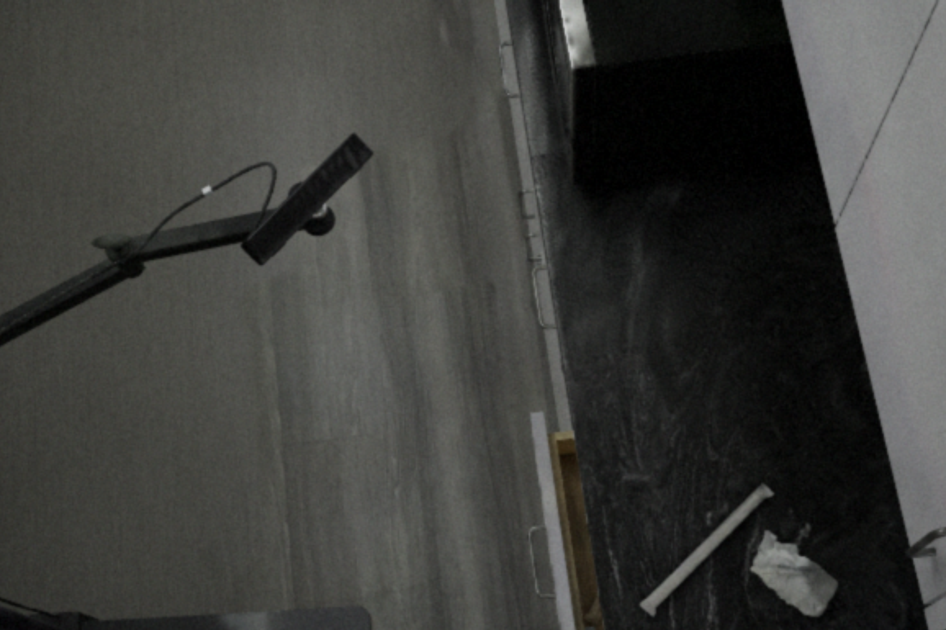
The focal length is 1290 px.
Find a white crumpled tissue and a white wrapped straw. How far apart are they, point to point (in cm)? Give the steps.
White crumpled tissue: pixel (789, 585), depth ≈ 167.9 cm
White wrapped straw: pixel (665, 588), depth ≈ 172.3 cm
Difference in the image plane ≈ 15.5 cm
Depth difference = 172.3 - 167.9 = 4.4 cm
Distance = sqrt(difference in the image plane^2 + depth difference^2) = sqrt(15.5^2 + 4.4^2) = 16.1 cm
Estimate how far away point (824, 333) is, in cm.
182.9
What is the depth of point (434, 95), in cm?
298.7
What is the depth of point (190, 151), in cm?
299.1
